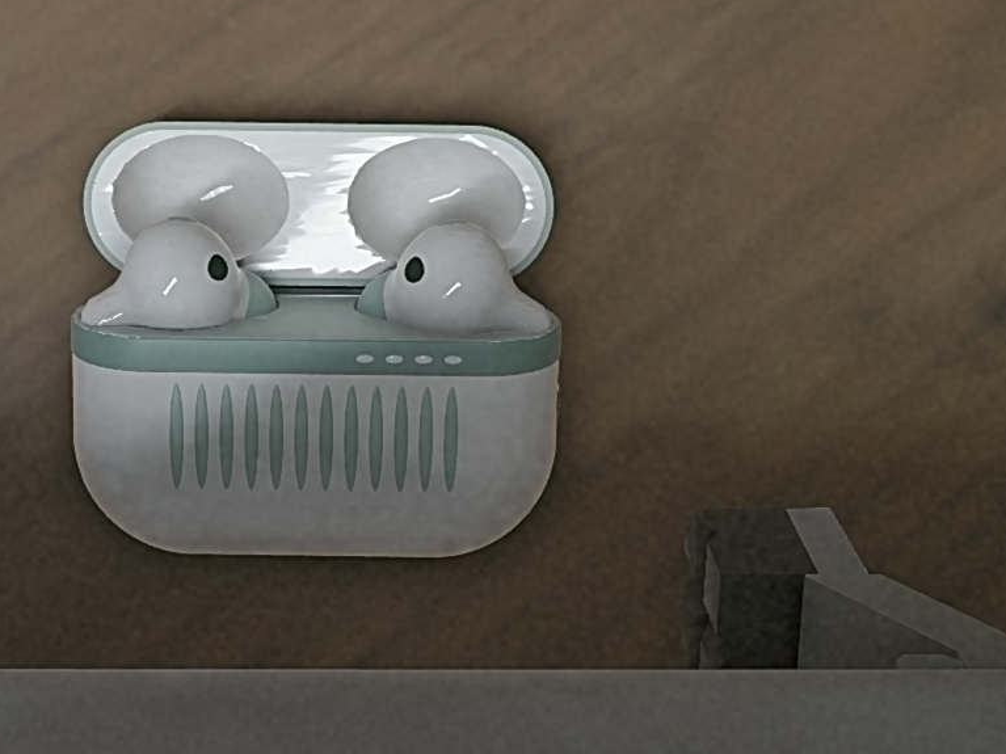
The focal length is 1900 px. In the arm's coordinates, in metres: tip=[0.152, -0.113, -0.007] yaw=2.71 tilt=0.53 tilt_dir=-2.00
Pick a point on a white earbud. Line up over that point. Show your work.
White earbud: at (462, 289)
Going straight down, the gripper lands at: (321, 575)
Gap right in the image ~ 0.017 m
Gap up in the image ~ 0.033 m
Image right, in the arm's axes = (cos(yaw), sin(yaw)) = (cos(2.71), sin(2.71)) = (-0.908, 0.418)
Image up, in the arm's axes = (-sin(yaw), cos(yaw)) = (-0.418, -0.908)
Move = gap right * image right + gap up * image up = 0.017 * (-0.908, 0.418) + 0.033 * (-0.418, -0.908) = (-0.029, -0.023) m
Target = tip + move = (0.152, -0.113) + (-0.029, -0.023) = (0.123, -0.136) m
Distance to move = sqrt((-0.029)**2 + (-0.023)**2) = 0.037 m
Already lined up (within 0.02 m)? 0.037 >= 0.02, so no
